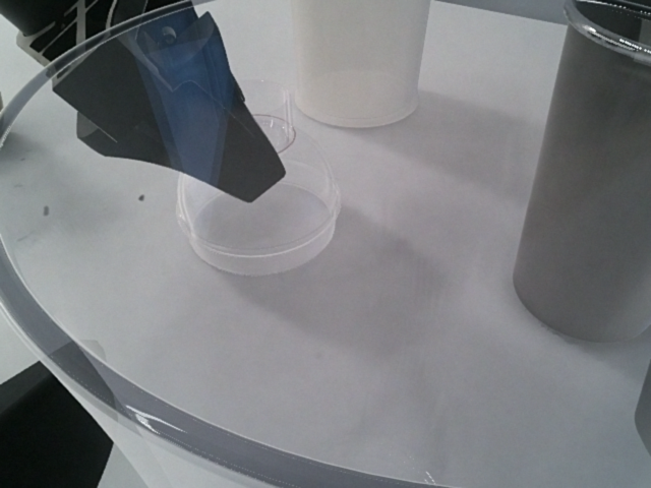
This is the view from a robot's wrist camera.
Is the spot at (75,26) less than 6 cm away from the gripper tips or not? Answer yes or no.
no
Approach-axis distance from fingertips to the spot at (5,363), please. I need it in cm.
9.7
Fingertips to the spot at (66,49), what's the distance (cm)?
12.7
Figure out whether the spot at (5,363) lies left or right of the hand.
left
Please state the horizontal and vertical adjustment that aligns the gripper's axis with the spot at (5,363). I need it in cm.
left: 14.6, down: 6.6
